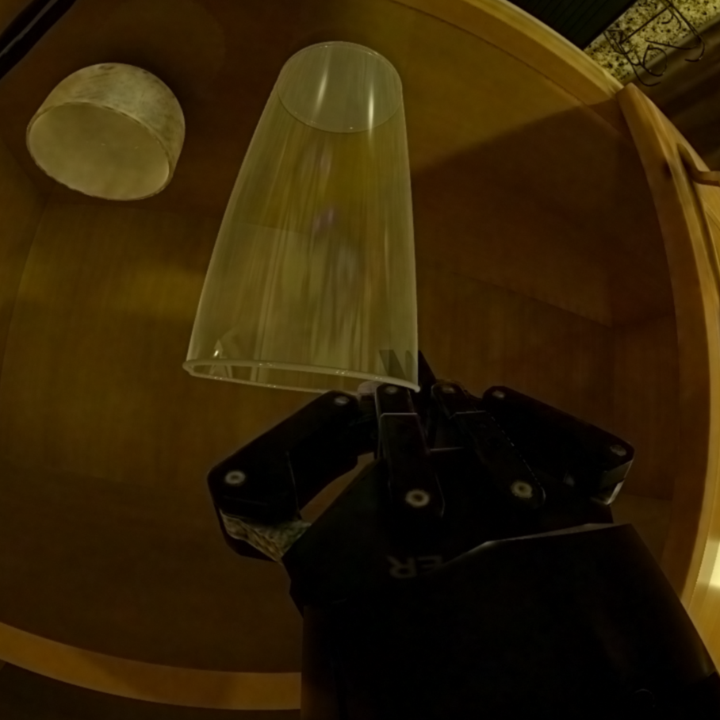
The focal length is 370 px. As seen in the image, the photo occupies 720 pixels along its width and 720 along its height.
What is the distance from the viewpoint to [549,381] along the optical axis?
1.591ft

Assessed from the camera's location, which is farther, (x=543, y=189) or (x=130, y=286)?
(x=130, y=286)

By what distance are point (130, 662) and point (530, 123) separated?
1.102 feet

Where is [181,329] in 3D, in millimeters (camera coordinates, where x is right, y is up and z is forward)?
(-175, 31, 335)

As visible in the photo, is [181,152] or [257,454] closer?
[257,454]

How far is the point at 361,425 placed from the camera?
0.12 m

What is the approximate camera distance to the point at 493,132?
0.687 feet

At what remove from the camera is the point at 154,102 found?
14.7 centimetres

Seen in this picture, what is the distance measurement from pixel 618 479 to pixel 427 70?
22.0cm

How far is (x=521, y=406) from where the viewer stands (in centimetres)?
12.0

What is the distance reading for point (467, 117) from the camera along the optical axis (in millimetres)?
201

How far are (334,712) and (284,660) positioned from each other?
0.09 meters

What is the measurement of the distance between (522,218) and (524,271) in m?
0.12

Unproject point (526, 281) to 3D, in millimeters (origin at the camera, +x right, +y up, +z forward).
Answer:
(215, 102, 442)

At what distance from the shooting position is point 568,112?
0.17 meters

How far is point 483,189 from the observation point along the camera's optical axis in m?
0.28

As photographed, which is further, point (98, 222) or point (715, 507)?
point (98, 222)
